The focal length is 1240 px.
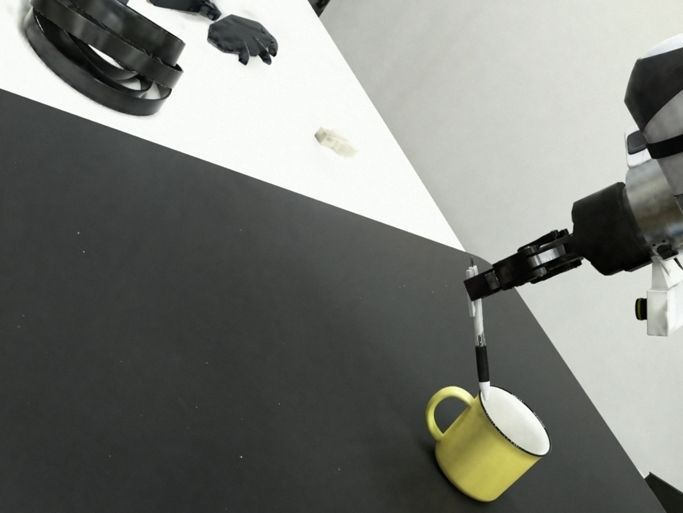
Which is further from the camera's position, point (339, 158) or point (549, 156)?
point (549, 156)

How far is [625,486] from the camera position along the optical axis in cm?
153.8

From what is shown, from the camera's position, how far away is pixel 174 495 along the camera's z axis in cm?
99.0

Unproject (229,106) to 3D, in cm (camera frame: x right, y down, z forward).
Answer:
(-15.6, -21.0, 173.1)

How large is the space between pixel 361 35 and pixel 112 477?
2162 mm

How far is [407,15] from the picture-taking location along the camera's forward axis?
2905 mm

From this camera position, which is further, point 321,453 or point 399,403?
point 399,403

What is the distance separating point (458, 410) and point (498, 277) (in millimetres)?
322

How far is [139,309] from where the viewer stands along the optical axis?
3.800ft

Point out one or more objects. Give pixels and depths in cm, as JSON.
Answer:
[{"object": "yellow cup", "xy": [500, 454], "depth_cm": 124.1}, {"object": "black coiled band", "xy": [143, 30], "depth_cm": 147.0}]

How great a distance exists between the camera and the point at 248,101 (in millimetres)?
1789

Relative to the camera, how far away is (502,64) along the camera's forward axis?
271.8cm

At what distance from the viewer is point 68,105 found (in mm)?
1432

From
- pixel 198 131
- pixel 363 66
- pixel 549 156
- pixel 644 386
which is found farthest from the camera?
pixel 363 66

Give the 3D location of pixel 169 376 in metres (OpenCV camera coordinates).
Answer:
(-0.154, 0.107, 1.109)

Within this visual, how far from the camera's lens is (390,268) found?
5.222 ft

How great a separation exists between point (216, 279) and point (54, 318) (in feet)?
0.837

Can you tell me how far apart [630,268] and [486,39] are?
1729mm
